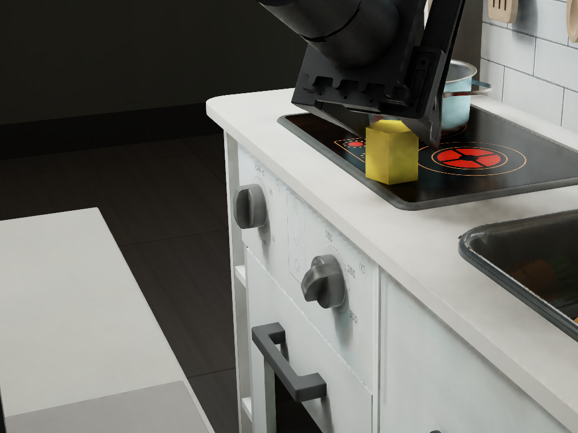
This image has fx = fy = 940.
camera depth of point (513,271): 62.4 cm
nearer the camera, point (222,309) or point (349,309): Point (349,309)
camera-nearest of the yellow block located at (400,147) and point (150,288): The yellow block located at (400,147)
